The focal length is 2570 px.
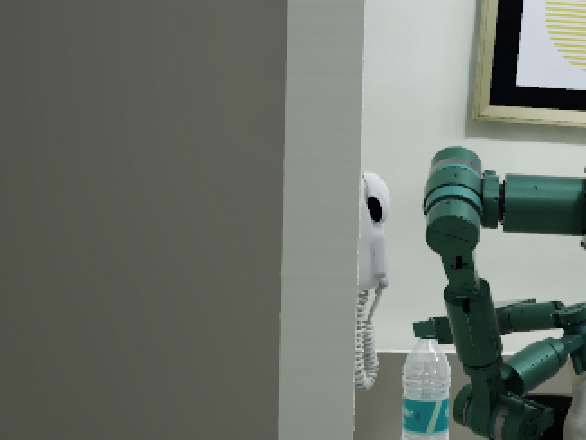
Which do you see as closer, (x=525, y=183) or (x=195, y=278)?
(x=195, y=278)

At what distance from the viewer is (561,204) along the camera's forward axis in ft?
11.442

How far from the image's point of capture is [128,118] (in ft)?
10.368

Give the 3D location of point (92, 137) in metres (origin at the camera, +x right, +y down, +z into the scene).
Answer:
(-0.245, -0.101, 3.165)

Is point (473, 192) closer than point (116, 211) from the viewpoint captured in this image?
No

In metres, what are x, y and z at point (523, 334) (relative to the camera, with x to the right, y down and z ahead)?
(0.391, 0.194, 4.351)

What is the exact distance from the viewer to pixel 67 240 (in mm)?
3192

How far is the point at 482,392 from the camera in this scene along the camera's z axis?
3.644 meters

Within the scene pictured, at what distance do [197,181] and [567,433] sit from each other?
4.016 ft

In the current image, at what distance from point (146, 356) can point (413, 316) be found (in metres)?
1.179

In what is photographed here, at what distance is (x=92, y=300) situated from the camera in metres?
3.209

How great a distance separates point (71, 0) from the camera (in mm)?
3128

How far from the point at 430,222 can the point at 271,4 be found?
0.476 meters

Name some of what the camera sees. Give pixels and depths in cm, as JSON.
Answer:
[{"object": "clear plastic water bottle", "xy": [430, 431], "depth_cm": 409.3}, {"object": "white hair dryer", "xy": [375, 197], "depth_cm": 396.6}]

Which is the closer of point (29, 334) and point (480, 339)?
point (29, 334)

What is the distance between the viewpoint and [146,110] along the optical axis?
3159 millimetres

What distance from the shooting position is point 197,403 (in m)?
3.241

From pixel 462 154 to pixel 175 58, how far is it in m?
0.571
